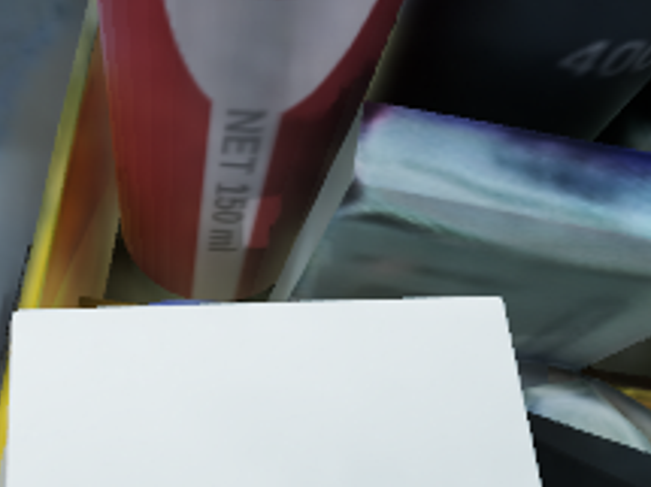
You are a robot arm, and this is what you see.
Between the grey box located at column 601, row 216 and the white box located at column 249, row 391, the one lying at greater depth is the grey box.
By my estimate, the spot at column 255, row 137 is 15.9 cm from the camera.
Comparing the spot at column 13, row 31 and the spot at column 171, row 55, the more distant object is the spot at column 13, row 31.
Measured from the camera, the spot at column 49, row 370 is 5.9 cm away.
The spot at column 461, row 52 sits 15.8 cm from the camera.
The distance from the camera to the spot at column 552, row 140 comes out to 15.0 cm.
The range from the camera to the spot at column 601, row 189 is 14.7 cm.
